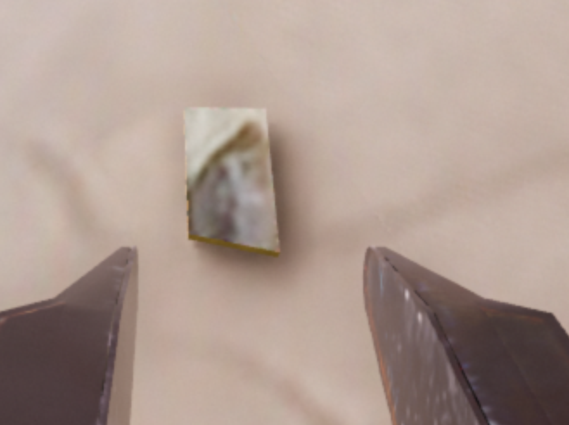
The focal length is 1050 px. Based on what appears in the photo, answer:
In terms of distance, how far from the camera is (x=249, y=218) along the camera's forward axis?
0.547ft

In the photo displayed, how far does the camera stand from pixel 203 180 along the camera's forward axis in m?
0.168

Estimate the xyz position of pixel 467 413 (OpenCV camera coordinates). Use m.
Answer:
(0.015, 0.016, 0.086)

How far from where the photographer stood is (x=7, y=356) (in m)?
0.089

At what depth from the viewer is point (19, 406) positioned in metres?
0.082

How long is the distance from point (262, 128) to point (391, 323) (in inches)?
2.39

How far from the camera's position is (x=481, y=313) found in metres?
0.102

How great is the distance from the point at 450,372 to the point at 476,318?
0.033 ft

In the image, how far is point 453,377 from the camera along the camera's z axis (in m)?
0.091

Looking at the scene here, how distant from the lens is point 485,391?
8.8cm

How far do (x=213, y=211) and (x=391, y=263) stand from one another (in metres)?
0.050

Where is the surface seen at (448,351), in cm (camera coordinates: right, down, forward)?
(1.4, 1.2, 9.4)

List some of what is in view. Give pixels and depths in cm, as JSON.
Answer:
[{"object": "small mottled chip", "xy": [223, 180], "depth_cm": 16.8}]

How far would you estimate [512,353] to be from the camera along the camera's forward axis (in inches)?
3.71

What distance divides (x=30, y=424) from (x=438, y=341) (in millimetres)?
38

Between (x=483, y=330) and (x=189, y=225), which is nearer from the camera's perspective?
(x=483, y=330)
